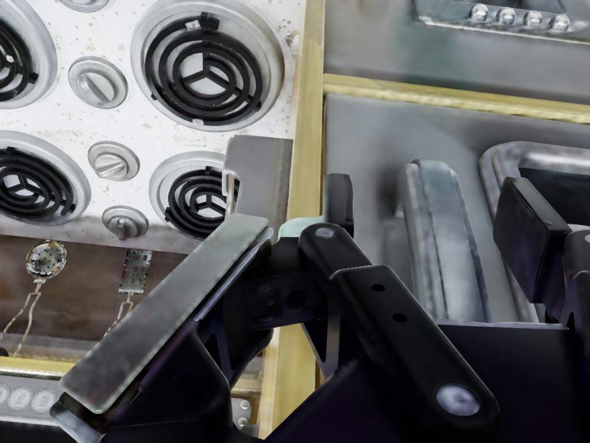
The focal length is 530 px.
The hob knob at column 95, row 92 vs the slotted ladle at column 33, row 252: is the first one nearer the camera?
Yes.
Camera-to-spatula at column 132, row 263 range? (in cm)
Looks like 57.3 cm.
Which is nearest the camera out of the spot at column 274, row 303 and the spot at column 324, row 94?
The spot at column 274, row 303 sits closer.
